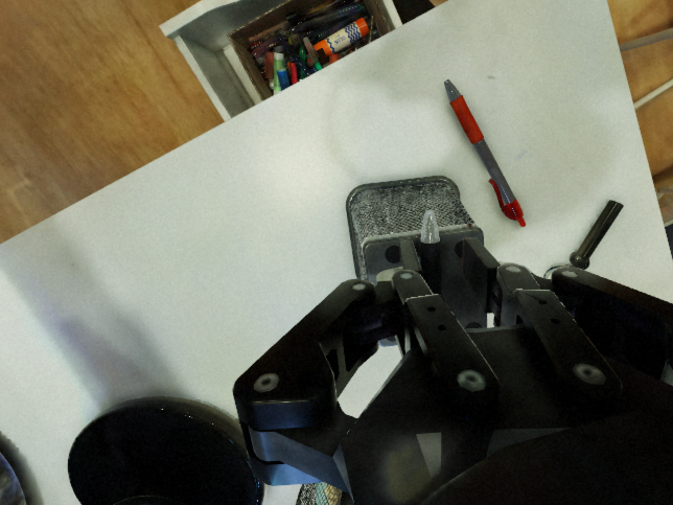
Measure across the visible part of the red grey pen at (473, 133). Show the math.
Physical size ≈ 14.0 cm
Endpoints: (447, 80), (520, 226)
Size in pixels = √((520 − 447)² + (226 − 80)²) = 163 px
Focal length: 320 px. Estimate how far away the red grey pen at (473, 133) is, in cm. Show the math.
Depth = focal length × physical size / size in pixels = 320 × 14.0 / 163 = 27.5 cm
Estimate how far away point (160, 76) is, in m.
0.900
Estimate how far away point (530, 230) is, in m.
0.294
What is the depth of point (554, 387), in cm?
7.2
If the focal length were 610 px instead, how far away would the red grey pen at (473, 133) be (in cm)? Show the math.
Depth = focal length × physical size / size in pixels = 610 × 14.0 / 163 = 52.4 cm
